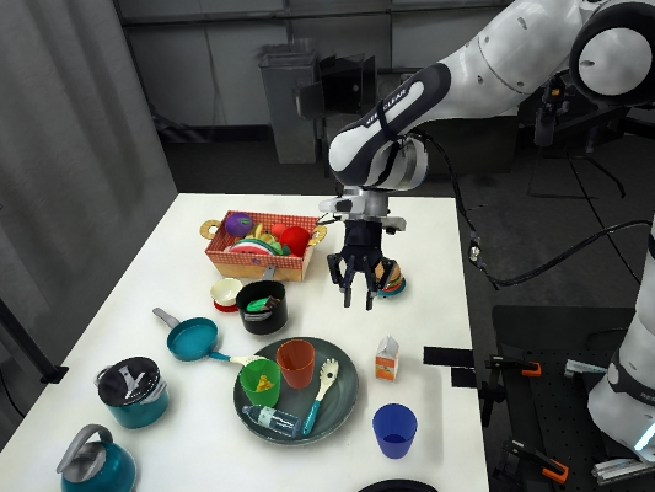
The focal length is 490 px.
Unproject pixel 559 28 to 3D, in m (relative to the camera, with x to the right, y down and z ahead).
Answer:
(0.275, -0.257, 0.571)

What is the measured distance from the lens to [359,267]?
3.098ft

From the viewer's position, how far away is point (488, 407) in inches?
42.37

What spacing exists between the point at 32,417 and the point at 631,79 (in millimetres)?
1174

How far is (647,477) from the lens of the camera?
0.792 meters

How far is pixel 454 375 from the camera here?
1.014 meters

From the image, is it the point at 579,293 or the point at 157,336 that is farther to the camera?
the point at 579,293

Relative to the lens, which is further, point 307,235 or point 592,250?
point 592,250

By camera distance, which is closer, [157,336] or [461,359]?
[461,359]

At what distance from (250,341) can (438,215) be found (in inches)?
26.84

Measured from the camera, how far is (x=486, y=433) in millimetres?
1733

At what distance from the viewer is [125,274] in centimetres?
135.2

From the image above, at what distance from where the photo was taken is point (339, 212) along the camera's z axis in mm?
894

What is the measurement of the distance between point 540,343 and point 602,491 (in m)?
0.320

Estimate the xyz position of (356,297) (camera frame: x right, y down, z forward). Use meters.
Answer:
(0.074, 0.127, 1.218)

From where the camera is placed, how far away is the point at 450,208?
4.879 feet

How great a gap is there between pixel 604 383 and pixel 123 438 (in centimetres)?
89.3
